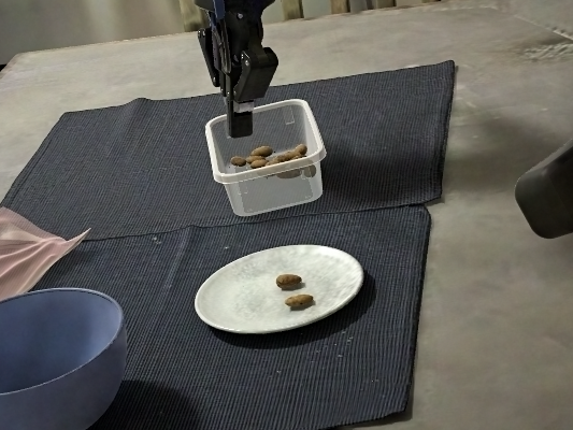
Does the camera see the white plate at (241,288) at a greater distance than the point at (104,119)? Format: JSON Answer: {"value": false}
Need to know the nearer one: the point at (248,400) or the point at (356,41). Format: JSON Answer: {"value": "point at (248,400)"}
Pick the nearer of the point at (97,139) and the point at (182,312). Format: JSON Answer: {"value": "point at (182,312)"}
